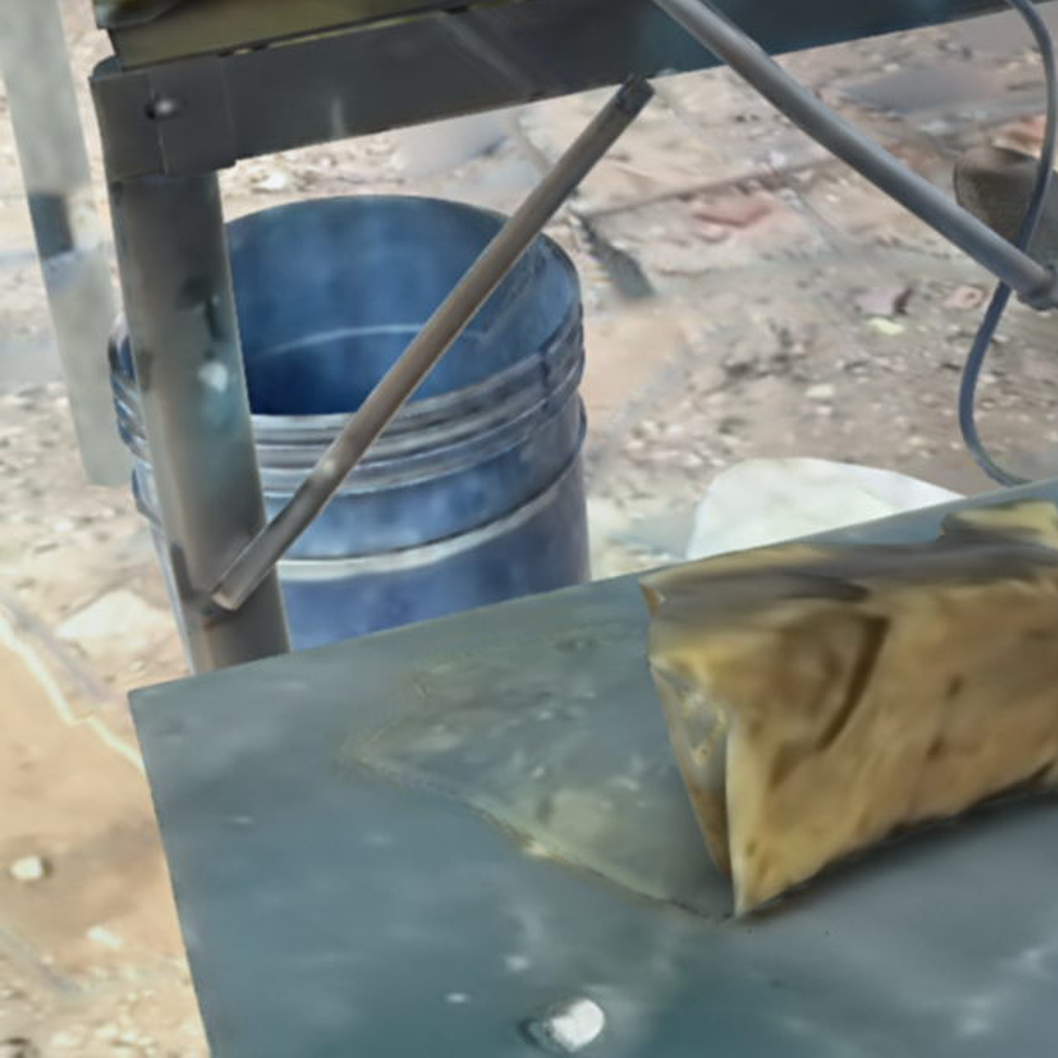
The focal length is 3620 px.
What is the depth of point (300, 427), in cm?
209.7
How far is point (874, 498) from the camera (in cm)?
210.9
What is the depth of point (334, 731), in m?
1.029
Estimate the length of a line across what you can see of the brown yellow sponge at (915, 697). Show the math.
Physical size ≈ 8.1 cm
Endpoints: (859, 543), (957, 813)
Apparent size = √((957 − 859)² + (813 − 543)²) = 287 px
